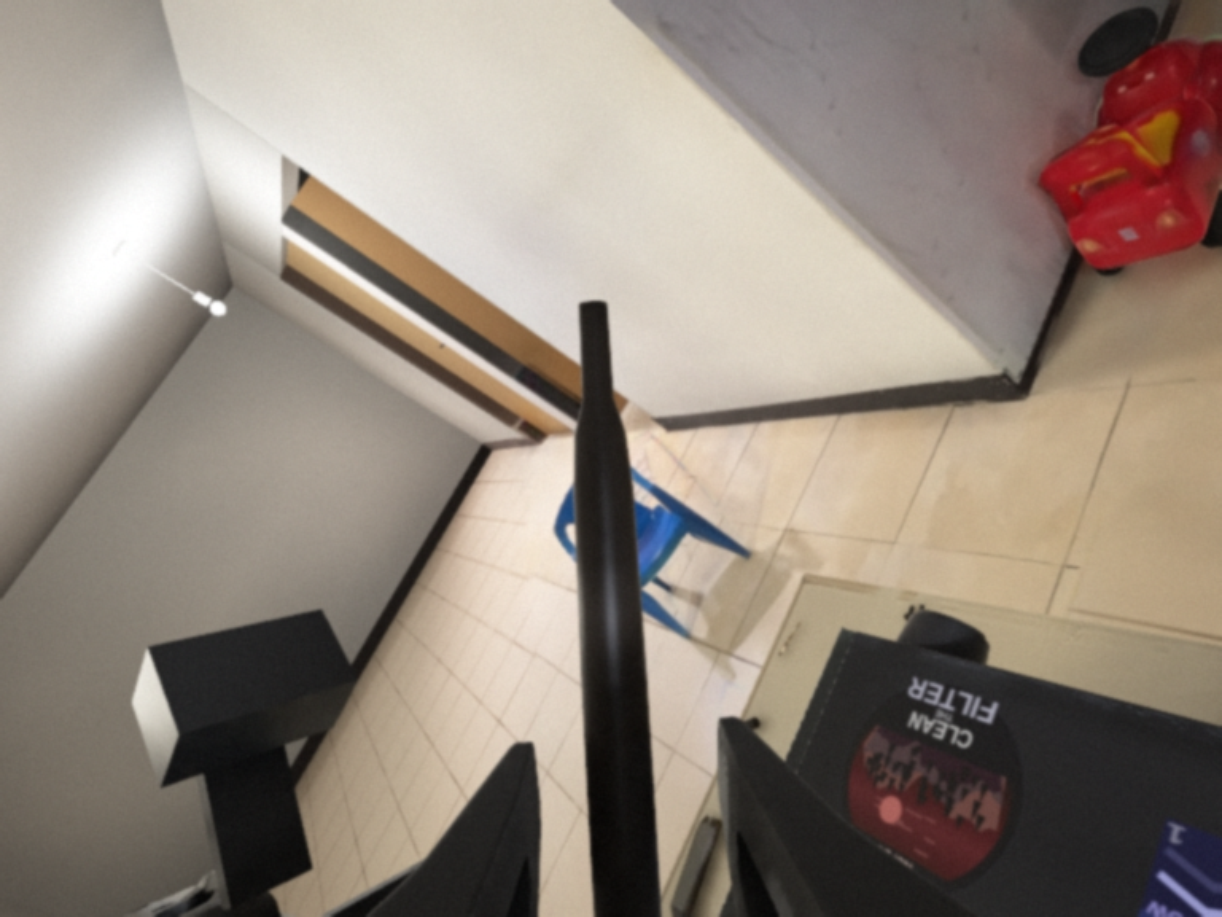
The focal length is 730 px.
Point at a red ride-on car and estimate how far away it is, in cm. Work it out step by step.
Position in the image: (1141, 169)
Endpoints: (1129, 8), (1129, 263)
Span in pixels = 263 - 8 = 255 px
Physical span ≈ 54.9 cm
Distance = focal length * physical span / span in pixels = 730 * 54.9 / 255 = 157.2 cm
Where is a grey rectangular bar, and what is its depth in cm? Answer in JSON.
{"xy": [702, 850], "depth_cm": 61.2}
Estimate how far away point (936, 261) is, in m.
1.725
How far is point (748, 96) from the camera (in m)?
1.510
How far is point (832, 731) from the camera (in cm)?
32.6
